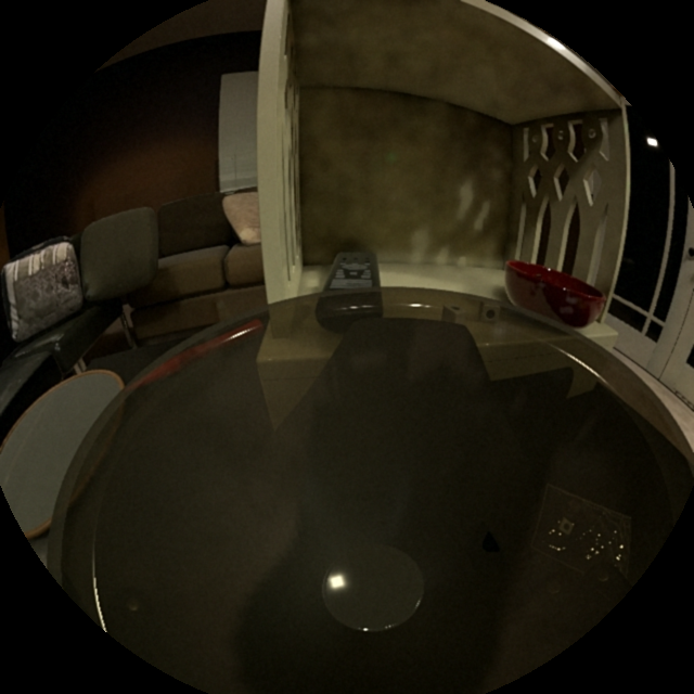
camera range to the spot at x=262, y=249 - 15 cm
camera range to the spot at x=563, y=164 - 21 cm
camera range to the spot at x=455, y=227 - 37 cm
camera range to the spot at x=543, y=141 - 23 cm
